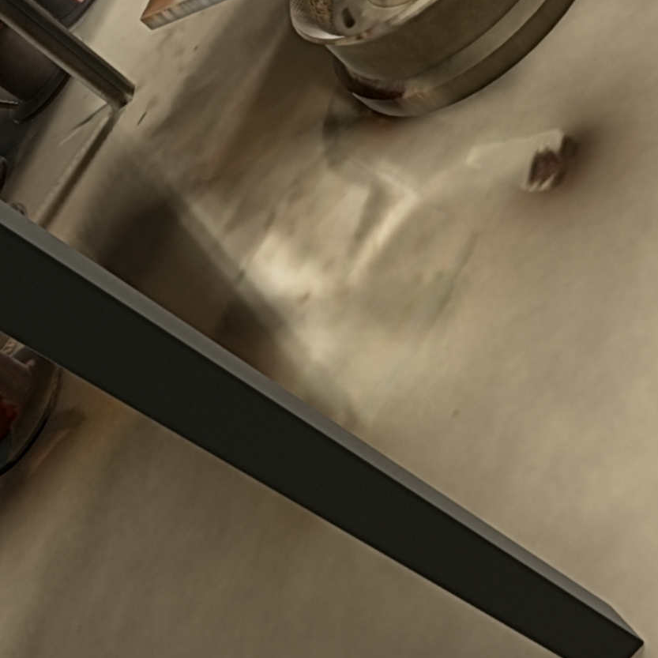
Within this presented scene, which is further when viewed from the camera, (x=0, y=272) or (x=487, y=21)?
(x=487, y=21)

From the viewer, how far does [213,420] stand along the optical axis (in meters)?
0.58

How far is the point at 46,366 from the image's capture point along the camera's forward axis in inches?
66.51

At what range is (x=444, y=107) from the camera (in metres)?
1.34

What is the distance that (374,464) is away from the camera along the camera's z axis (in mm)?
645

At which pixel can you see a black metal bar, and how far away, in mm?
(118, 92), 2014 mm

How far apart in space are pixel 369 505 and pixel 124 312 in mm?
211

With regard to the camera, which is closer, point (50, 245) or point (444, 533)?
point (50, 245)

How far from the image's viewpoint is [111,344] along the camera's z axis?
0.53 meters

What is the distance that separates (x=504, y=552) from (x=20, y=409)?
1.10 meters

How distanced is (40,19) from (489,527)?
147.4 centimetres

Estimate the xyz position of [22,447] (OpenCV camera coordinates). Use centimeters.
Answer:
(-46.0, 17.8, 161.8)

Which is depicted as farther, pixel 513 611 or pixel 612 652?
pixel 612 652

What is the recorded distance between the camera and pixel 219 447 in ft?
1.92

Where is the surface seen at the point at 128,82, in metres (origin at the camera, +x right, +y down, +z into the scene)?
(-0.383, -0.470, 2.038)

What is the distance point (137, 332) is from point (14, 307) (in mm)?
62

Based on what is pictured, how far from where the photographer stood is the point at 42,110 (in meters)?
2.33

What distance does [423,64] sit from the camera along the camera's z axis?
4.309 feet
